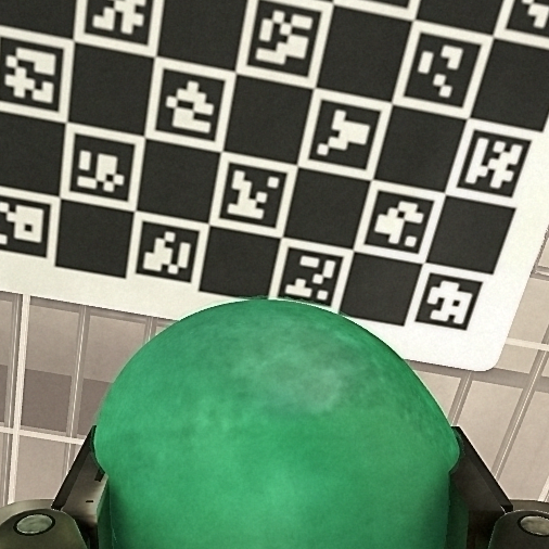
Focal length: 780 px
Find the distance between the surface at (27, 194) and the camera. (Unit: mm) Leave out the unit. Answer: 205
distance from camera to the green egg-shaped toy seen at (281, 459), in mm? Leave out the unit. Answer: 115
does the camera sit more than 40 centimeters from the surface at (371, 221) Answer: no
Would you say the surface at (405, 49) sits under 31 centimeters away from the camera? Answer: yes
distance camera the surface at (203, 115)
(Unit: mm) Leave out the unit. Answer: 199
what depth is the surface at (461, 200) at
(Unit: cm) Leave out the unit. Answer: 21.0
